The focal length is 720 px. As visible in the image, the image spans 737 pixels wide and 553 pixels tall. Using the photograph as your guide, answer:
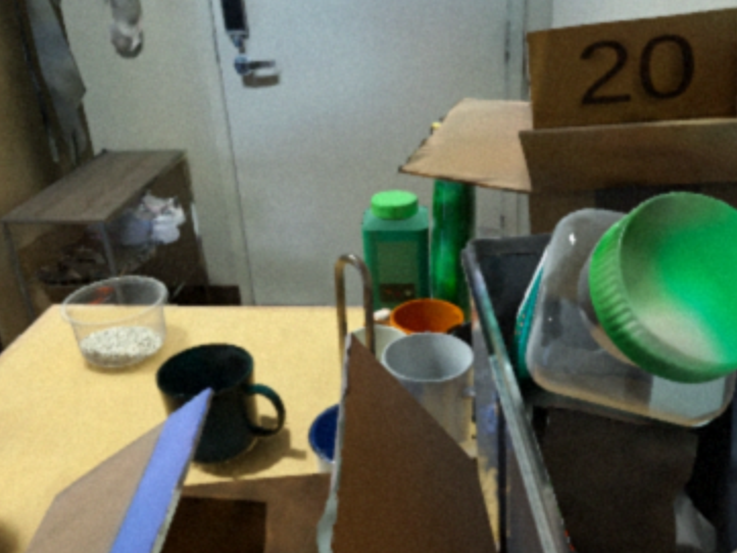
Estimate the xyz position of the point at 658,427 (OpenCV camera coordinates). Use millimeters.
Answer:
(107, 56, 266)

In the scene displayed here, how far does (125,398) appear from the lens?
88.5 centimetres

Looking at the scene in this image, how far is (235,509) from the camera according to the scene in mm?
331

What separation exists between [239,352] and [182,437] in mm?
500

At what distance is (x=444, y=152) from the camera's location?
0.61 meters

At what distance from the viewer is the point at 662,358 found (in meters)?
0.21

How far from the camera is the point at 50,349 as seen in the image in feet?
3.29

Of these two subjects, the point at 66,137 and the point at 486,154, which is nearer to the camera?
the point at 486,154

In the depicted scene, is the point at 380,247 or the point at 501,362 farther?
the point at 380,247

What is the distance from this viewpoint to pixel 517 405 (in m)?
0.24

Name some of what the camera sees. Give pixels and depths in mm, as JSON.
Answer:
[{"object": "open cardboard box", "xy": [652, 107], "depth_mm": 544}, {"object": "metal paper towel holder", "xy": [360, 268], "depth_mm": 464}, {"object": "clear bowl", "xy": [111, 323], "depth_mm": 902}]

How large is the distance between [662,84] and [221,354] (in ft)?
1.73

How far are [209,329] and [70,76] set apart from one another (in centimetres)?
147.2

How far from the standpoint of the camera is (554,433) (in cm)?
27.6

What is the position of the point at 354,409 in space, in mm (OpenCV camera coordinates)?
(-5, 49, 266)

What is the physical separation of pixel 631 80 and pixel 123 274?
67.52 inches

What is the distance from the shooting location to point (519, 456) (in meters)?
0.23

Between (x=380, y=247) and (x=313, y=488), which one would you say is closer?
(x=313, y=488)
